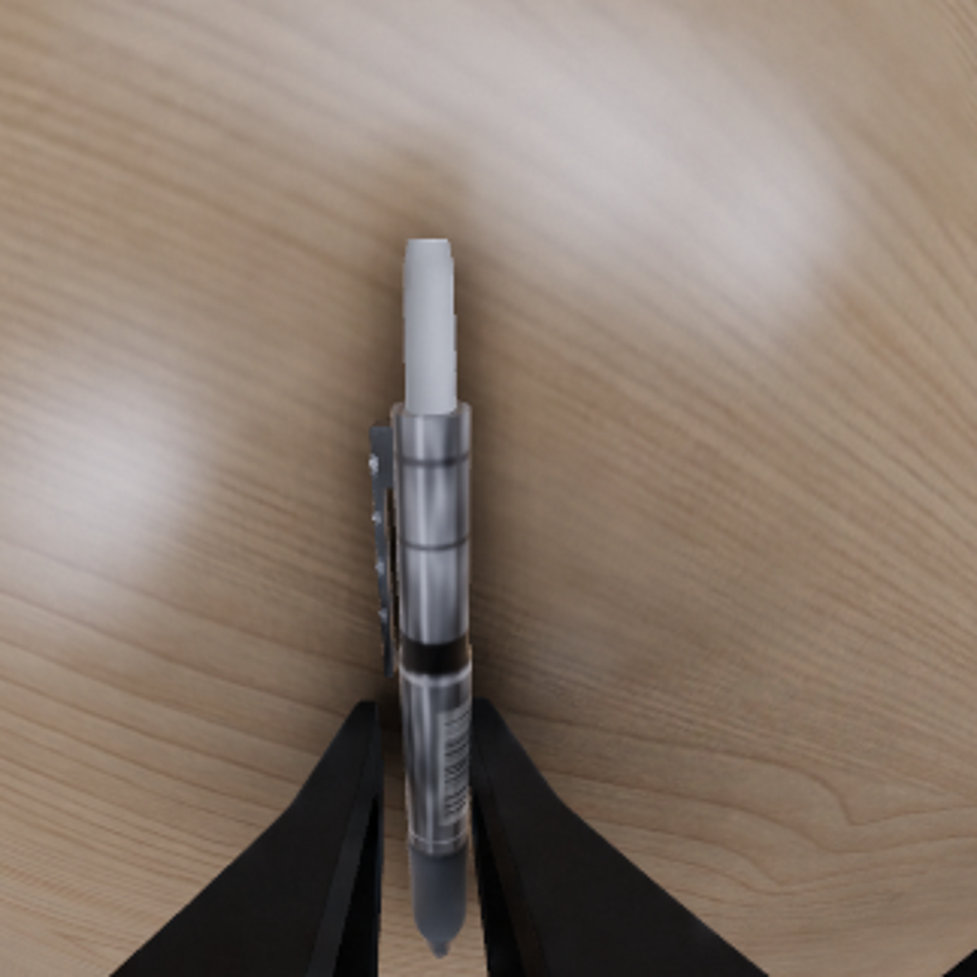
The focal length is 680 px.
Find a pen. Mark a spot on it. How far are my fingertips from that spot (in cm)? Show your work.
Where the fingertips would meet: pixel (423, 725), depth ≈ 10.9 cm
Pen: pixel (415, 431), depth ≈ 7.7 cm
Forward = object depth - fingertip depth = 7.7 - 10.9 = -3.2 cm
Right of the fingertips ≈ 0.0 cm
Down from the fingertips ≈ -4.3 cm
Total distance = √(forward² + right² + down²) = √((-3.2)² + 0.0² + (-4.3)²) = 5.4 cm
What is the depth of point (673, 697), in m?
0.11
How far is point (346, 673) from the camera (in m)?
0.10
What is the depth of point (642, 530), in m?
0.09
